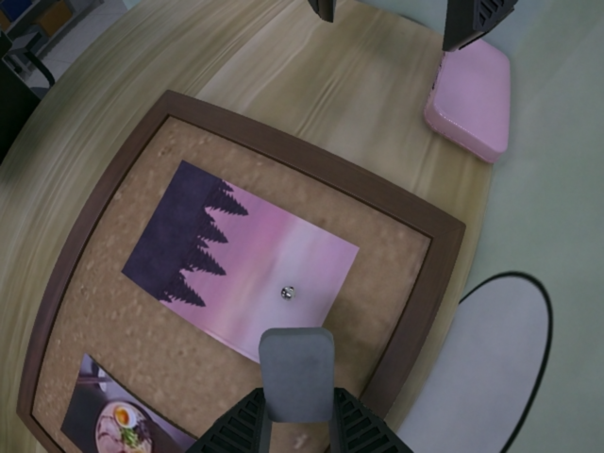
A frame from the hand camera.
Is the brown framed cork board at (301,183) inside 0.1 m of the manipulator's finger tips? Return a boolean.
False
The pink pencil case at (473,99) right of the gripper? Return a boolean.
True
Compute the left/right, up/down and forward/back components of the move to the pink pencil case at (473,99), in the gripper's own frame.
Right 0.173 m; up 0.151 m; forward 0.182 m
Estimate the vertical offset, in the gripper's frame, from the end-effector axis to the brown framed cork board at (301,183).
Up 0.065 m
